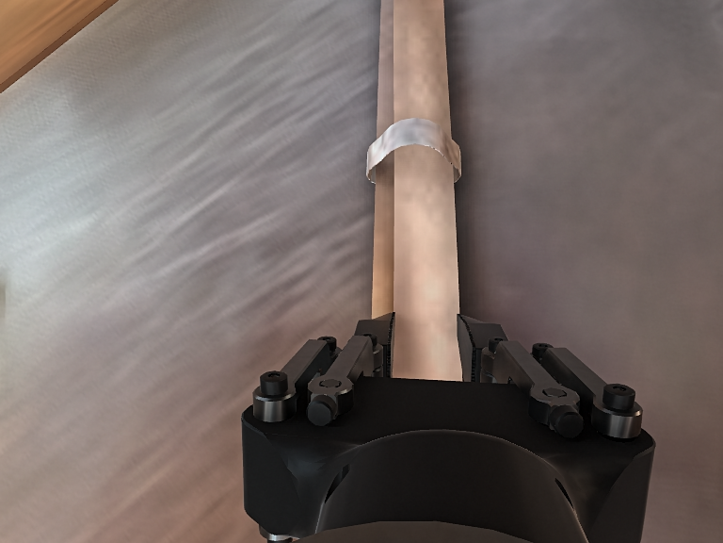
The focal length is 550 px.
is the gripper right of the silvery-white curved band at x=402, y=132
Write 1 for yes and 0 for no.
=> 1
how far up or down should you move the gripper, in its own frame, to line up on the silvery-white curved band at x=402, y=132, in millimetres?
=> up 80 millimeters
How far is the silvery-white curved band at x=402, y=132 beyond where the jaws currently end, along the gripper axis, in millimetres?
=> 13 millimeters
